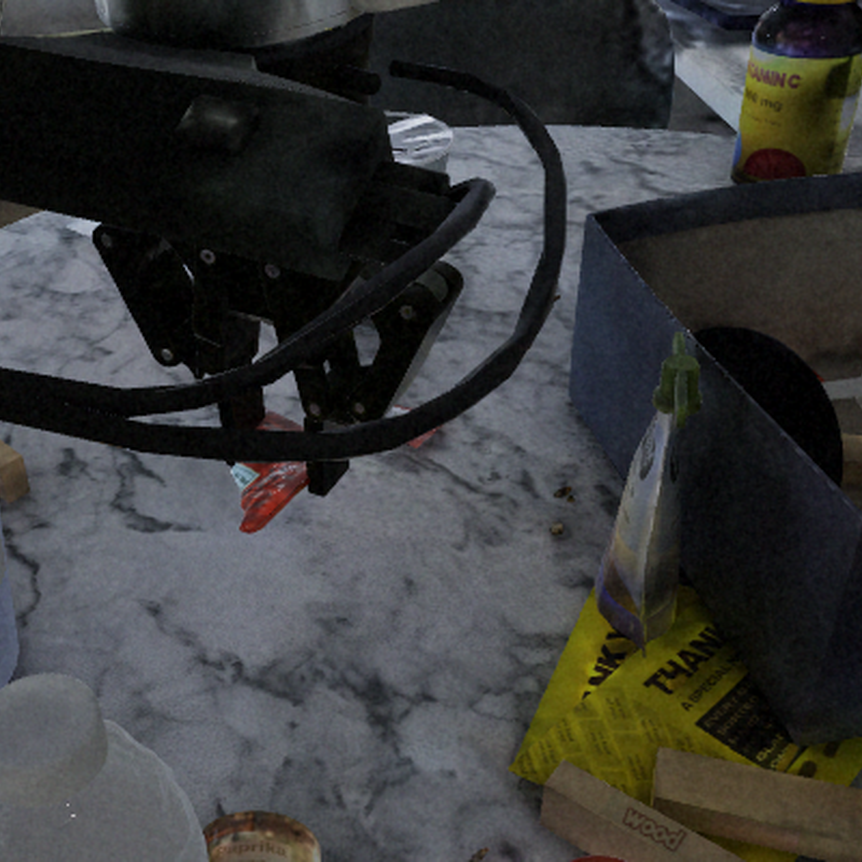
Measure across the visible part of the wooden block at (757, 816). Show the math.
Physical span ≈ 2.9 cm
Edge pixels: (752, 844), (768, 769)
Span in pixels = √((768 − 752)² + (844 − 769)²) = 77 px
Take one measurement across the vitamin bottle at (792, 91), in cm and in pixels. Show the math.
Physical span ≈ 8.0 cm
Edge pixels: (745, 84), (857, 102)
Span in pixels = √((857 − 745)² + (102 − 84)²) = 113 px
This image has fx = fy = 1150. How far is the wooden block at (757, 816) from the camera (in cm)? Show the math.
Distance from the camera = focal length × physical span / span in pixels = 1150 × 2.9 / 77 = 43.3 cm
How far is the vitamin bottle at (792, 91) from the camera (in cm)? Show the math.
Distance from the camera = focal length × physical span / span in pixels = 1150 × 8.0 / 113 = 81.4 cm
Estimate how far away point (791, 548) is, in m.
0.448
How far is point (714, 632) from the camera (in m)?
0.522
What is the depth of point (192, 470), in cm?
64.5
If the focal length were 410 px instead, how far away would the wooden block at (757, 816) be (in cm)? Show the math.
Distance from the camera = focal length × physical span / span in pixels = 410 × 2.9 / 77 = 15.4 cm
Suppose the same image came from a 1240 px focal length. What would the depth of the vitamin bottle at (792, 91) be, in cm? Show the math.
Distance from the camera = focal length × physical span / span in pixels = 1240 × 8.0 / 113 = 87.8 cm
